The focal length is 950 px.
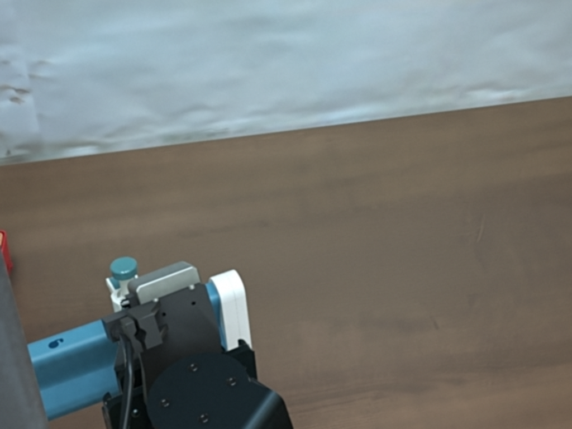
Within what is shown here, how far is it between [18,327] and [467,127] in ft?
3.918

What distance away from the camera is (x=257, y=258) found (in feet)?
3.683

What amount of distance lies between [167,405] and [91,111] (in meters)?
0.741

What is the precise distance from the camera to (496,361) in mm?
1049

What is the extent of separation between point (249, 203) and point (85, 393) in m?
0.477

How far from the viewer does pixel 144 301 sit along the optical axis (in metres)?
0.584

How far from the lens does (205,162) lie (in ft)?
4.000

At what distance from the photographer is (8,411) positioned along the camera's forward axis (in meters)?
0.150

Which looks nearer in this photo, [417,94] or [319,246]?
[319,246]

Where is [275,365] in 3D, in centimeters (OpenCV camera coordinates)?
(-1.2, 16.3, 102.7)

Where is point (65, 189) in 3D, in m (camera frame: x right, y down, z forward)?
(-0.272, -0.031, 1.175)

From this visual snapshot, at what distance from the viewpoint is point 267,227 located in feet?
3.788

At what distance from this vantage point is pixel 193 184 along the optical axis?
1.193 meters

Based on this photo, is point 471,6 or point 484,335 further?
point 471,6

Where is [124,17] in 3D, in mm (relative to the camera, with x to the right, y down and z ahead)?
(-186, -228, 1098)

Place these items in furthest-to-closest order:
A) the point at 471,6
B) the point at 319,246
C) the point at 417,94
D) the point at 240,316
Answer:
the point at 417,94, the point at 471,6, the point at 319,246, the point at 240,316

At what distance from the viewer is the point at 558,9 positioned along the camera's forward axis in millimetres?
1274

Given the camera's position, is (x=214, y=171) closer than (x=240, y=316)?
No

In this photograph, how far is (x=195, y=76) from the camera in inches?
46.82

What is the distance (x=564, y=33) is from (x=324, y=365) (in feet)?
1.976

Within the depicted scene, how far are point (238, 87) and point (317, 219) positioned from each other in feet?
0.667

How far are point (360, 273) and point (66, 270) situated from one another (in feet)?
1.116

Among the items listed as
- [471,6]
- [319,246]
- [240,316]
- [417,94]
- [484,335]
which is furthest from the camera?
[417,94]
